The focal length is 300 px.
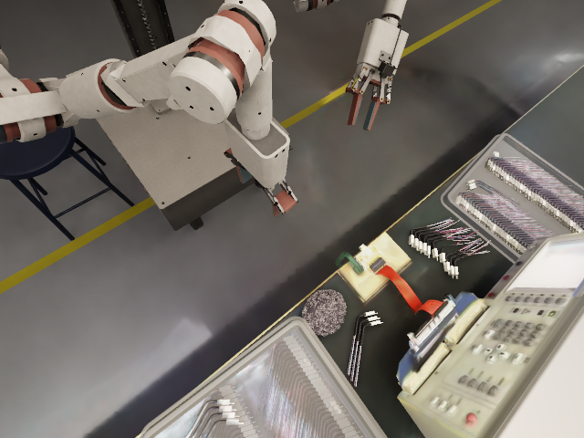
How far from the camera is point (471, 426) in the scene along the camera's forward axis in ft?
1.100

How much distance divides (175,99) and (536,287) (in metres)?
0.556

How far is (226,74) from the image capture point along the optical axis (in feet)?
0.678

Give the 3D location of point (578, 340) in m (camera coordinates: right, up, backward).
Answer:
(0.347, -0.147, -0.367)

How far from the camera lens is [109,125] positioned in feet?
3.676

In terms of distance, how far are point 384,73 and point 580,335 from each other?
521 millimetres

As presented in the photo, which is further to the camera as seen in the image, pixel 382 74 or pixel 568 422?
pixel 382 74

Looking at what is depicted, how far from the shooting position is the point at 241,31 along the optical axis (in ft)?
0.698

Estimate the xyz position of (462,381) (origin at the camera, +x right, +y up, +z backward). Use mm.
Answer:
(221, -212, -394)

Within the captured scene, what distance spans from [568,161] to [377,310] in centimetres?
69.5

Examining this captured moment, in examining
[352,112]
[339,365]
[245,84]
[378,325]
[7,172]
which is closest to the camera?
[245,84]

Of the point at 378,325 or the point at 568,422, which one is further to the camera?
the point at 378,325

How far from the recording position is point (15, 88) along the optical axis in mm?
369

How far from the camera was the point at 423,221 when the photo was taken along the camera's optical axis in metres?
0.688

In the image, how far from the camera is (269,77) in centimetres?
28.2

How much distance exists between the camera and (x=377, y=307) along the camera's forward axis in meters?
0.598

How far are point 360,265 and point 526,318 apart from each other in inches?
10.46
